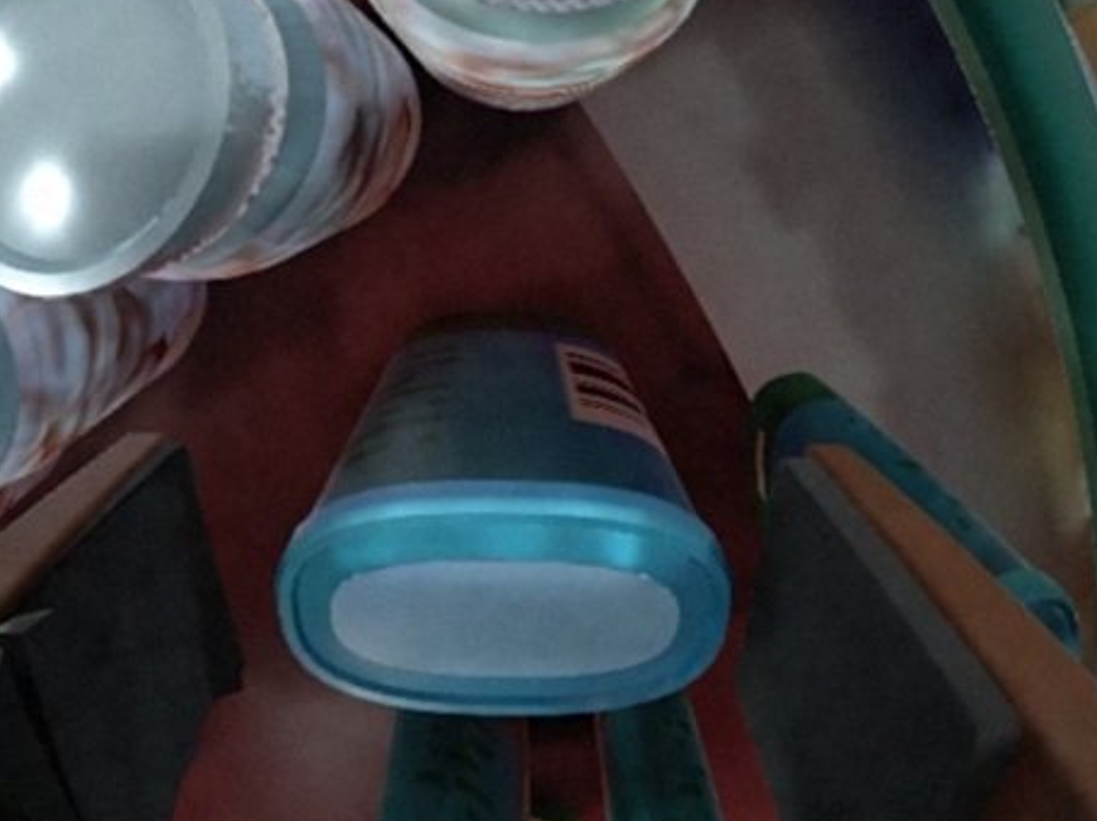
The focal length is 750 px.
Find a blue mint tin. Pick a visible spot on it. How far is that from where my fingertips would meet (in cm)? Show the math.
Where the fingertips would meet: pixel (484, 575), depth ≈ 6.8 cm
Blue mint tin: pixel (537, 472), depth ≈ 6.6 cm
Forward = object depth − fingertip depth = 6.6 − 6.8 = -0.2 cm
Right of the fingertips ≈ 0.5 cm
Down from the fingertips ≈ -0.9 cm
Total distance = √(forward² + right² + down²) = √((-0.2)² + 0.5² + (-0.9)²) = 1.0 cm
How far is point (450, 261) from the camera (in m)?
0.12
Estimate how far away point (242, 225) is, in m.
0.06
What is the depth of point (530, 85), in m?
0.07
